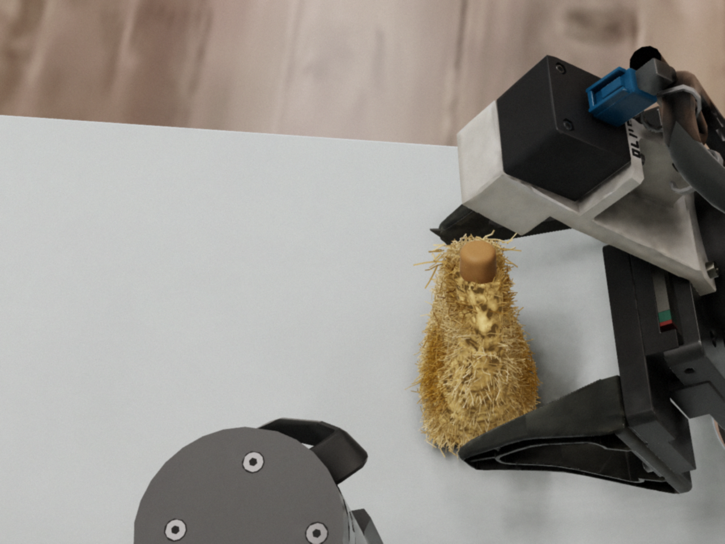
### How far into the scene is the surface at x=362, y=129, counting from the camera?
146.2 centimetres

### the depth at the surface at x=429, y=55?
149.3 centimetres

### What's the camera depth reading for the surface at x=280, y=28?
152.8 centimetres

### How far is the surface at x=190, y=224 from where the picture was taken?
56.4 centimetres

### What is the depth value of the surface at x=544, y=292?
53.6 centimetres

